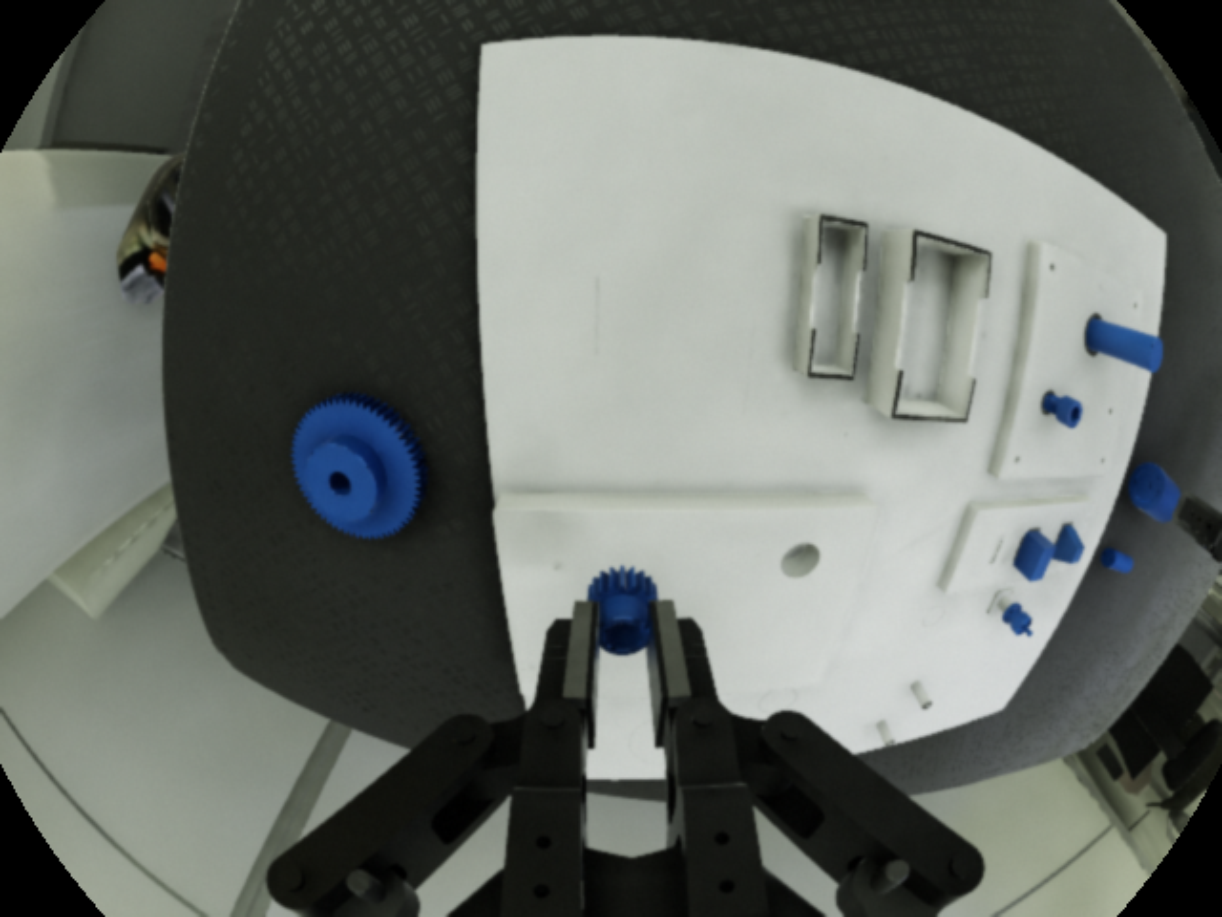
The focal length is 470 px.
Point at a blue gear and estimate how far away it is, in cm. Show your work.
Location: (621, 625)
Edge pixels: (622, 565), (622, 655)
Apparent size = 655 - 565 = 90 px
Physical size ≈ 2.7 cm
Distance = focal length × physical size / apparent size = 470 × 2.7 / 90 = 14.1 cm
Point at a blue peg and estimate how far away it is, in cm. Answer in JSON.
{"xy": [1108, 339], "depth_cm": 12.3}
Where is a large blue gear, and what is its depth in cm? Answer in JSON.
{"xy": [369, 497], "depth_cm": 16.2}
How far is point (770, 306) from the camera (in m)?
0.149
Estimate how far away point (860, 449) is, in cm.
17.0
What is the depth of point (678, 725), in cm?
8.5
